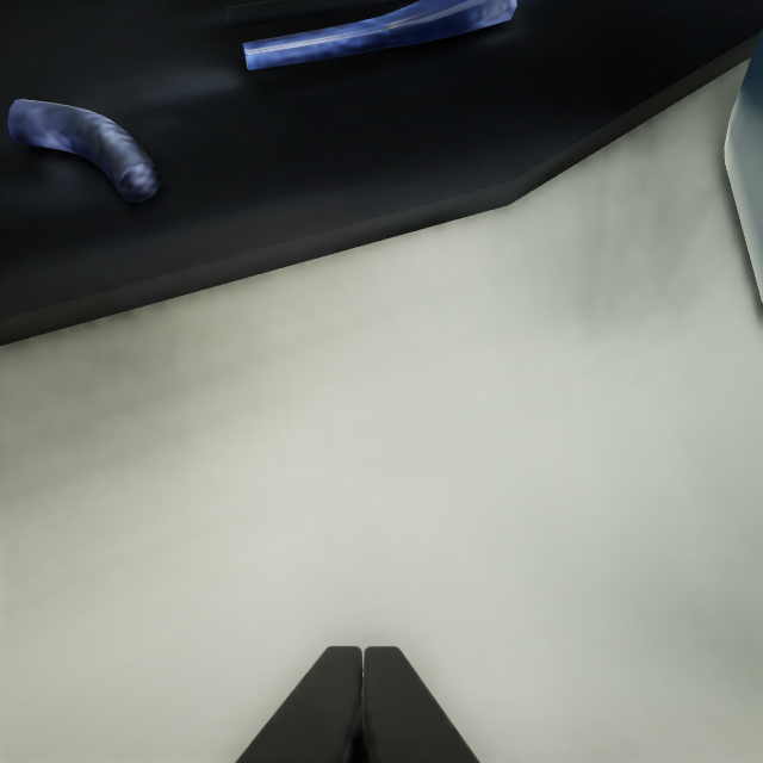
The fingertips lie closer to one of the spot at (198, 266) and the spot at (411, 140): the spot at (198, 266).
The three-part move needed to put the fingertips on the spot at (73, 134) is 5.2 cm left, 5.8 cm up and 7.5 cm forward.
